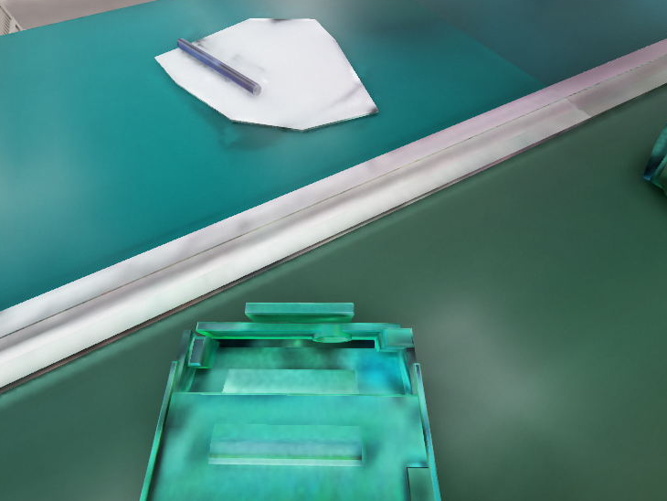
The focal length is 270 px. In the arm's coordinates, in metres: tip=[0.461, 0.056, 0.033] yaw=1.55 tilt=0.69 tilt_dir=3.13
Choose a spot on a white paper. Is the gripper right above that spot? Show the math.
White paper: at (313, 59)
Spot straight below the gripper: (292, 457)
Gap right in the image ≈ 0.009 m
Gap up in the image ≈ 0.260 m
Image right, in the arm's axes = (cos(yaw), sin(yaw)) = (cos(1.55), sin(1.55)) = (0.021, 1.000)
Image up, in the arm's axes = (-sin(yaw), cos(yaw)) = (-1.000, 0.021)
Move = gap right × image right + gap up × image up = 0.009 × (0.021, 1.000) + 0.260 × (-1.000, 0.021) = (-0.260, 0.014) m
New position = tip + move = (0.461, 0.056) + (-0.260, 0.014) = (0.201, 0.070) m
Distance to move = √((-0.260)² + 0.014²) = 0.260 m
Lined up (within 0.02 m)? 0.260 ≥ 0.02, so no
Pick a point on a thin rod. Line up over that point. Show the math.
Thin rod: at (212, 63)
Spot straight below the gripper: (292, 457)
Gap right in the image ≈ -0.069 m
Gap up in the image ≈ 0.246 m
Image right, in the arm's axes = (cos(yaw), sin(yaw)) = (cos(1.55), sin(1.55)) = (0.021, 1.000)
Image up, in the arm's axes = (-sin(yaw), cos(yaw)) = (-1.000, 0.021)
Move = gap right × image right + gap up × image up = -0.069 × (0.021, 1.000) + 0.246 × (-1.000, 0.021) = (-0.247, -0.064) m
New position = tip + move = (0.461, 0.056) + (-0.247, -0.064) = (0.214, -0.008) m
Distance to move = √((-0.247)² + (-0.064)²) = 0.255 m
Already lined up (within 0.02 m)? 0.255 ≥ 0.02, so no
